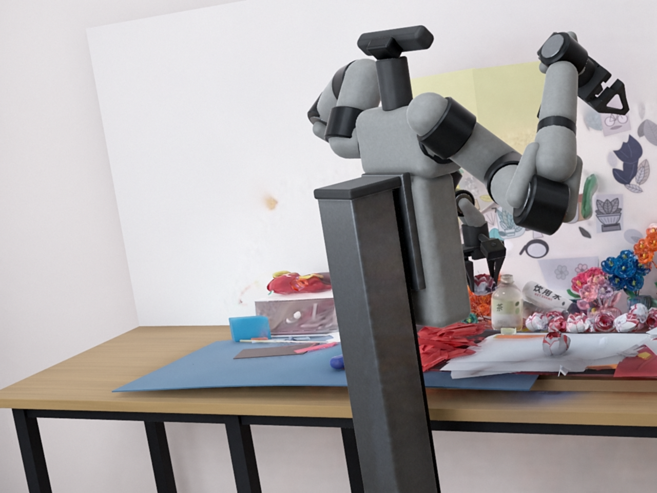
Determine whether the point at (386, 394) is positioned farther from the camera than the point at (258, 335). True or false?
False.
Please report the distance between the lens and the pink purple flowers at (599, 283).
2.76 m.
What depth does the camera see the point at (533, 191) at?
1.99 m.
